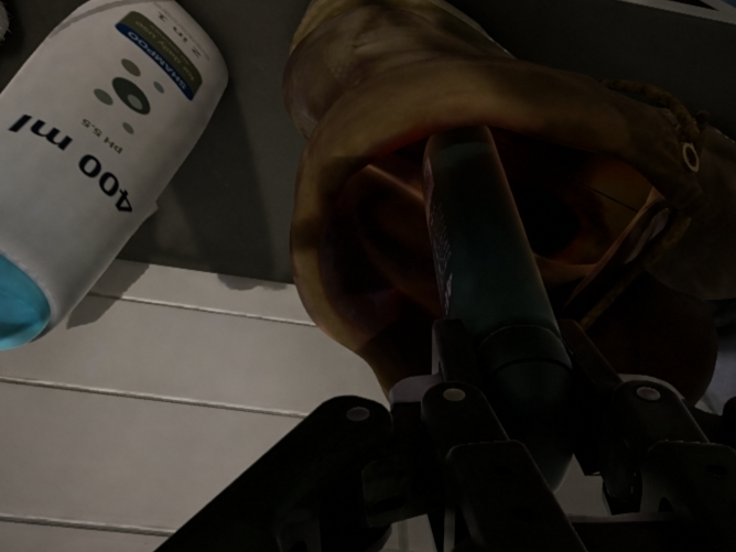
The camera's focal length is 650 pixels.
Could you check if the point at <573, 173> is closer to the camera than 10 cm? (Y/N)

N

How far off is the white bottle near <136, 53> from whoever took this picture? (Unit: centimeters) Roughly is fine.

approximately 26 cm

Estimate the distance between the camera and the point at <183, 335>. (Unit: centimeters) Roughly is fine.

approximately 37 cm

